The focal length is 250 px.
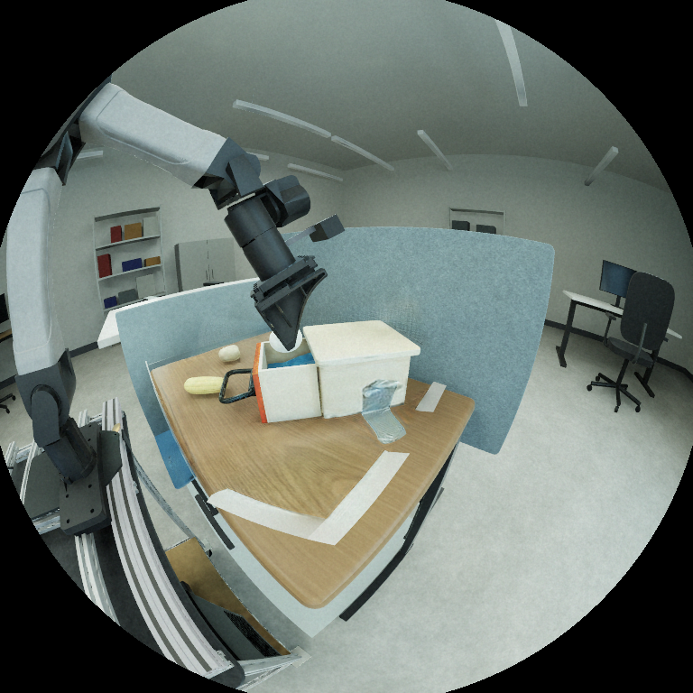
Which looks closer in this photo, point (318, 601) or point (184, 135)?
point (318, 601)

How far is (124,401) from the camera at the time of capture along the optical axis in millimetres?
1323

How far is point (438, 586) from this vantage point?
490 mm

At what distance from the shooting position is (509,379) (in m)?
0.354

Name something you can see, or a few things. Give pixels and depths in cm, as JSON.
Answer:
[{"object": "yellow corn", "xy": [194, 383], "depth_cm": 38.4}, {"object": "red fronted drawer", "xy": [273, 399], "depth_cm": 33.1}]

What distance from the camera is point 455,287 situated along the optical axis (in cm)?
37.7

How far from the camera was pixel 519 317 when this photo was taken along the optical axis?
319 mm

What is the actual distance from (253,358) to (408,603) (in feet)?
2.852

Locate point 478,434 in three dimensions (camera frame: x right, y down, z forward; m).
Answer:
(0.258, 0.171, 0.416)

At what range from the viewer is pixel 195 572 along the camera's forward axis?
392 millimetres

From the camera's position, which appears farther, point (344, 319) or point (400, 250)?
point (344, 319)

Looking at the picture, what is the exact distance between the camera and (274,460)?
0.903ft

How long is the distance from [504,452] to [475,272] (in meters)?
1.145

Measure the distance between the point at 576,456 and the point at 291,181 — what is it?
1.725 meters

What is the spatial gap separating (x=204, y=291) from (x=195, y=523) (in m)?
0.878

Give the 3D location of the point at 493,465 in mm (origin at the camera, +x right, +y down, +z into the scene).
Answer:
(717, 580, 970)

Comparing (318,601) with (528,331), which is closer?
(318,601)

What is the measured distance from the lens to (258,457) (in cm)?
27.7
